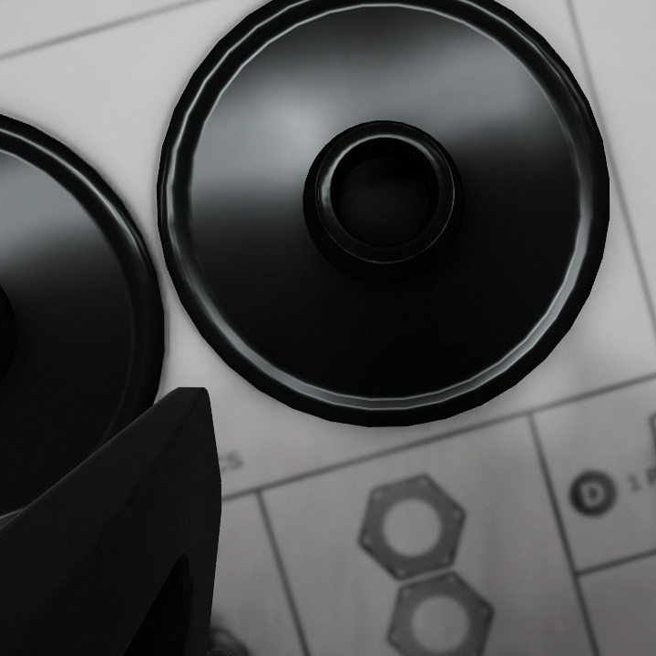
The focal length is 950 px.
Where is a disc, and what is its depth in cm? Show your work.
Pixel: (330, 131)
Edges: (157, 213), (609, 213)
Apparent size = 609 - 157 = 452 px
Actual size ≈ 7.5 cm
Distance from the camera = focal length · actual size / apparent size = 950 · 7.5 / 452 = 15.8 cm
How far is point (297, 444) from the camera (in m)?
0.166
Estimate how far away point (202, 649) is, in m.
0.083
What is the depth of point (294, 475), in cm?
16.6
